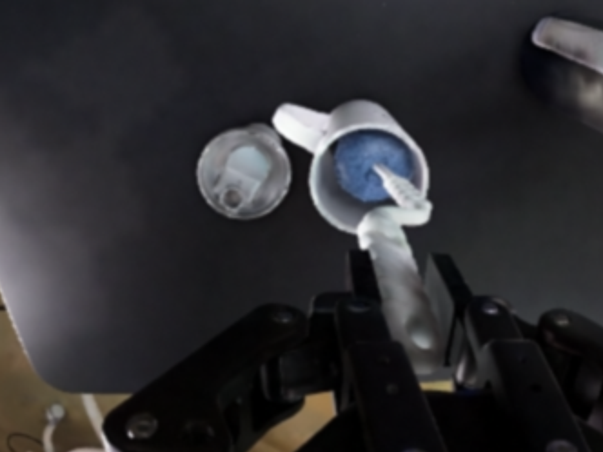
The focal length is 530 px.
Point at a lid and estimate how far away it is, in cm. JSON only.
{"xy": [240, 180], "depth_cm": 49.9}
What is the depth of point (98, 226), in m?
0.537
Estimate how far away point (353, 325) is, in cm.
12.0
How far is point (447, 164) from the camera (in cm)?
49.5
